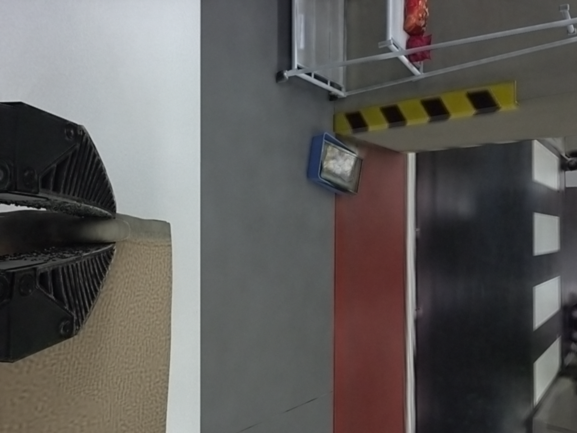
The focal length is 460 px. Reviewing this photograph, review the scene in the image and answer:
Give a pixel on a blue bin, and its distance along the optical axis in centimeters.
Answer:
(338, 161), 205.5 centimeters

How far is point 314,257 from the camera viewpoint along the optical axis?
2059mm

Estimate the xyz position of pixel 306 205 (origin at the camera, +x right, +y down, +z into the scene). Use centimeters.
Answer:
(7.8, -4.9, 201.7)

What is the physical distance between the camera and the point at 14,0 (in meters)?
0.37

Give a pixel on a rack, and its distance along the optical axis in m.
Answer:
(324, 34), 2.001 m

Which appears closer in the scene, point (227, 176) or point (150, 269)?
point (150, 269)

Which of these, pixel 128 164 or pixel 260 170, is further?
pixel 260 170

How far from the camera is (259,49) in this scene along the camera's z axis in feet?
5.88

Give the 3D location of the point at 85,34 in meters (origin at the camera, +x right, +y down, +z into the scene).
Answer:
(-0.184, -0.165, 0.414)

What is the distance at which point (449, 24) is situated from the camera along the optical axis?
1864mm

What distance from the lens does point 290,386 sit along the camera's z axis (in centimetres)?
190.9

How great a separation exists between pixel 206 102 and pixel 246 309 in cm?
76.2

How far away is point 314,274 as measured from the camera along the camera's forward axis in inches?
81.10

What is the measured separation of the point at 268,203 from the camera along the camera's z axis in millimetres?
1819

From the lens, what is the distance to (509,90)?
66.85 inches

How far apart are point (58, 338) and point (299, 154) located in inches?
73.61

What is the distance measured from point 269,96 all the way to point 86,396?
5.632 ft

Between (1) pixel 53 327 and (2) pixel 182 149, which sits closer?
(1) pixel 53 327

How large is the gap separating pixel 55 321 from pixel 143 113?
354mm
